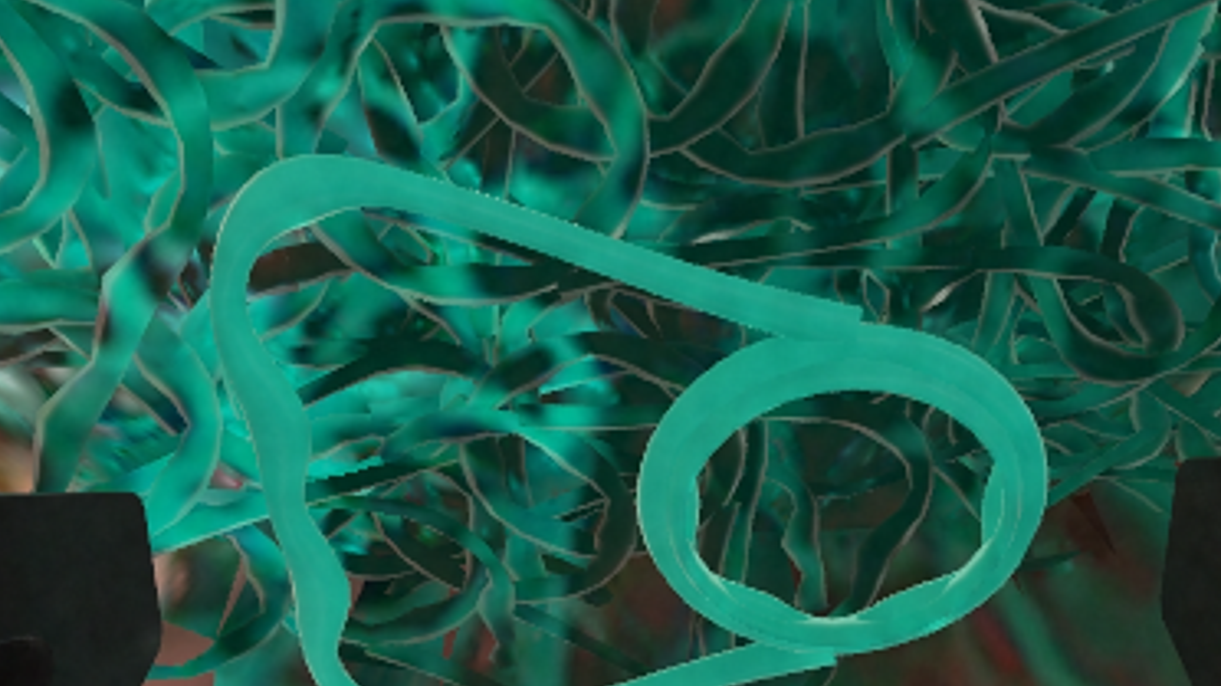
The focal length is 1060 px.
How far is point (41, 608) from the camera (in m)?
0.074
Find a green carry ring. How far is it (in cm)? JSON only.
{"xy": [280, 198], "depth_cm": 7.1}
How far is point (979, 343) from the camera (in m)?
0.134
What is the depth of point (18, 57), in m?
0.076
